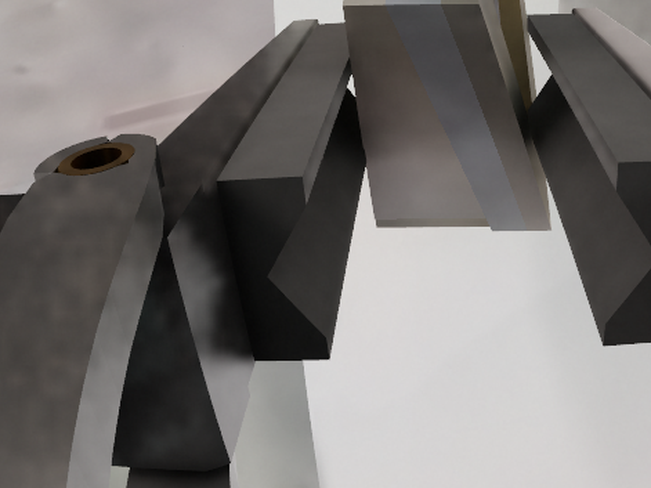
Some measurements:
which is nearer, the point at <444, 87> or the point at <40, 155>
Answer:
the point at <444, 87>
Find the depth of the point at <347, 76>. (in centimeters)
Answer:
approx. 9.1 cm
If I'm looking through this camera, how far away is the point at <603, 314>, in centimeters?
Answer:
approx. 6.5 cm
